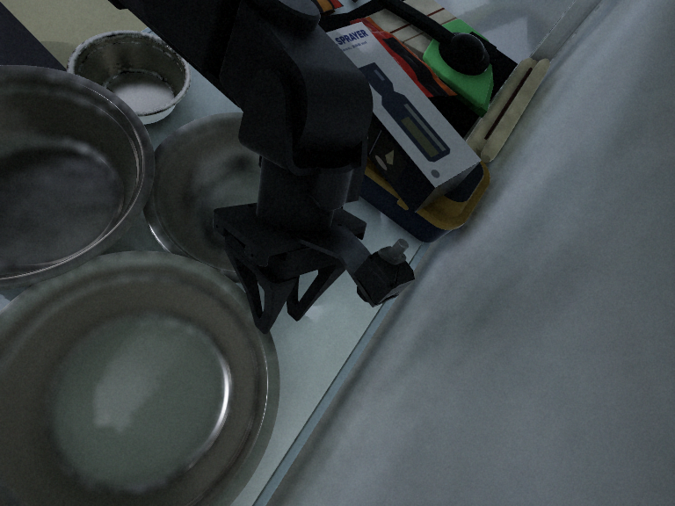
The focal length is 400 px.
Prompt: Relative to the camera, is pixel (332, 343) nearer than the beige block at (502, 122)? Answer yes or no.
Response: Yes

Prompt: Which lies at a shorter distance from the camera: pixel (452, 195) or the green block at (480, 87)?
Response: Pixel (452, 195)

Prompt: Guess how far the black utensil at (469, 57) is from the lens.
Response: 24.0 in

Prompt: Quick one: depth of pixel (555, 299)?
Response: 7.2 in

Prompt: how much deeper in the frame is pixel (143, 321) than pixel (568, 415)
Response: 11.5 in

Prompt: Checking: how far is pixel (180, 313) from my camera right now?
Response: 16.7 in

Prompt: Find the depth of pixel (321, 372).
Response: 17.4 in

